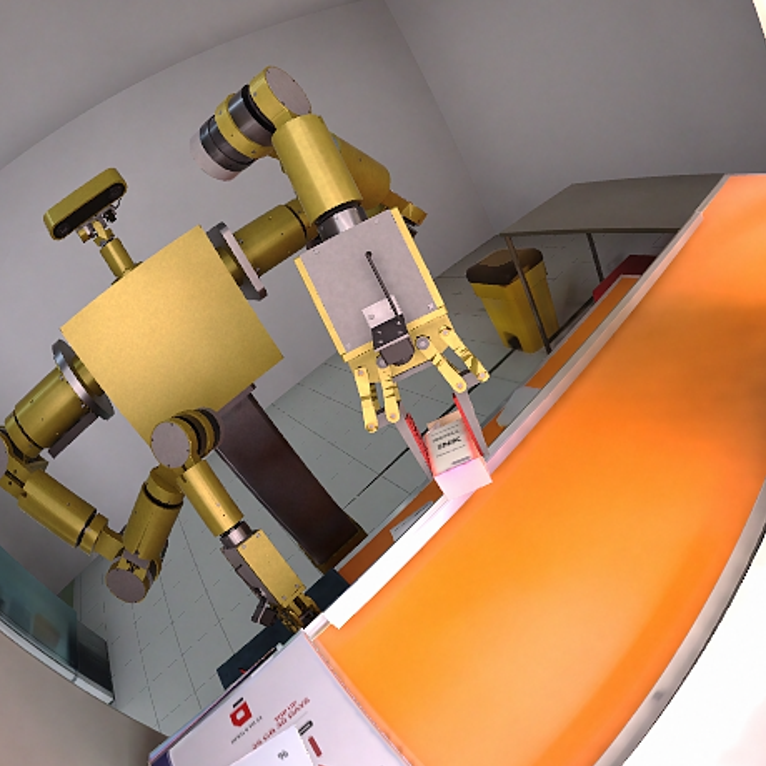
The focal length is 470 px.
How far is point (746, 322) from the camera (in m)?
0.48
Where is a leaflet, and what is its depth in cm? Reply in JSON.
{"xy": [237, 726], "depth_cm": 34.0}
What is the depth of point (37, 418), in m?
0.61
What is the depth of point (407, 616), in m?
0.39
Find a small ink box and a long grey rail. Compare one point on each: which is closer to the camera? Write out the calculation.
Small ink box: at (453, 450), depth ≈ 39.1 cm
Long grey rail: at (562, 380), depth ≈ 53.3 cm
Comparison: 39.1 < 53.3
Answer: small ink box
